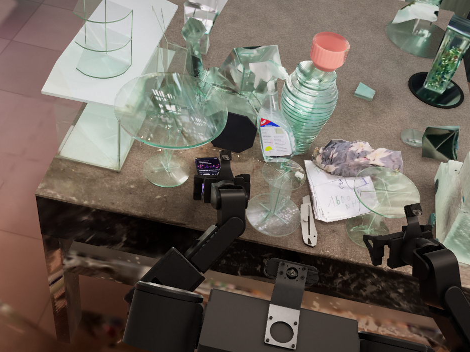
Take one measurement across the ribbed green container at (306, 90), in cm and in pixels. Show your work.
Real size: about 15.4 cm
Edge pixels: (284, 83), (337, 101)
Size in the image = sqrt((337 - 284)^2 + (101 - 83)^2) = 56 px
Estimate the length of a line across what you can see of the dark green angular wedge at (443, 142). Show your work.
Real size: about 11.0 cm
Edge pixels: (421, 141), (458, 143)
Size in the image = sqrt((458 - 421)^2 + (143 - 141)^2) = 37 px
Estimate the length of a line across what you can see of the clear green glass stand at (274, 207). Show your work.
Real size: about 20.5 cm
Edge pixels: (266, 234), (291, 160)
Size in the image = sqrt((291 - 266)^2 + (234 - 160)^2) = 78 px
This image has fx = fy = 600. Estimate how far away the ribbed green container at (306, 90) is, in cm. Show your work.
Depth = focal length * real size / size in the image = 600 * 15.4 / 56 = 165.0 cm
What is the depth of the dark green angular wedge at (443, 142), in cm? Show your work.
Depth = focal length * real size / size in the image = 600 * 11.0 / 37 = 178.4 cm
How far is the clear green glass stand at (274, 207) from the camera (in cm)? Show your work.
Depth = focal length * real size / size in the image = 600 * 20.5 / 78 = 157.7 cm
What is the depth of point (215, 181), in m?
1.50
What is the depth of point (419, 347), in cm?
100.6
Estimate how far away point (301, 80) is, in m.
1.62
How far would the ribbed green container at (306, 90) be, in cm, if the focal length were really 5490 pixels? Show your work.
Depth = focal length * real size / size in the image = 5490 * 15.4 / 56 = 1509.8 cm
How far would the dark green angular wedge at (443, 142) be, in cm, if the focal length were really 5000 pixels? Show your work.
Depth = focal length * real size / size in the image = 5000 * 11.0 / 37 = 1486.5 cm
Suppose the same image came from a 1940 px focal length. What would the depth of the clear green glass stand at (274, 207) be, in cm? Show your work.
Depth = focal length * real size / size in the image = 1940 * 20.5 / 78 = 509.9 cm
